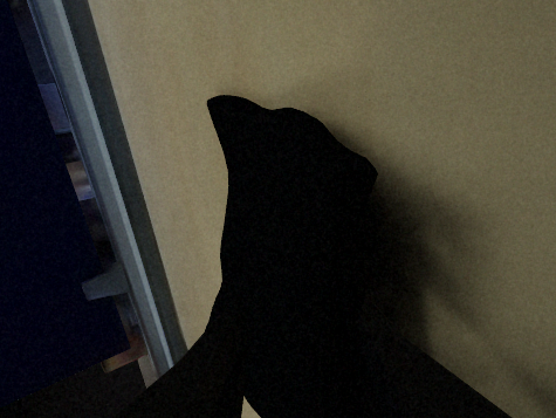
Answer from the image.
Looking through the camera, the point at (321,280) is about 8.5cm away.
Looking through the camera, the point at (184,282) is about 55.7cm away.
Looking through the camera, the point at (359,319) is about 8.5cm away.
